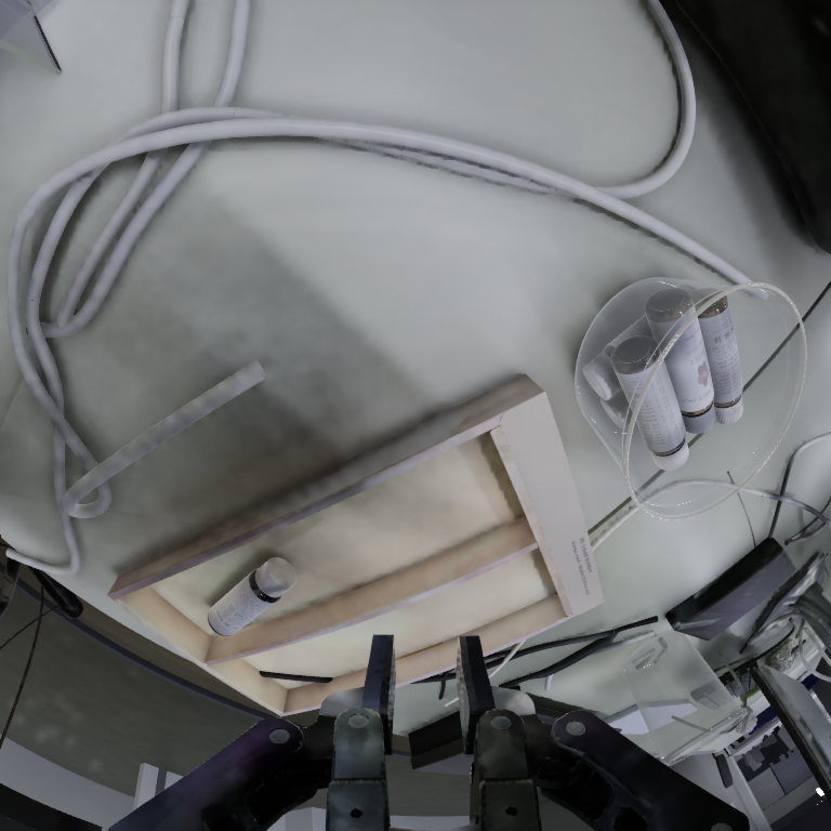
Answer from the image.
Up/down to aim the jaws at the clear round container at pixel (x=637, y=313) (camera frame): up
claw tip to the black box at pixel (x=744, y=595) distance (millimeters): 438
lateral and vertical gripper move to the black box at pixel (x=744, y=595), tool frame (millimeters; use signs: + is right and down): [364, 146]
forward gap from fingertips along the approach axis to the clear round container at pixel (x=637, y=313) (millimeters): 53
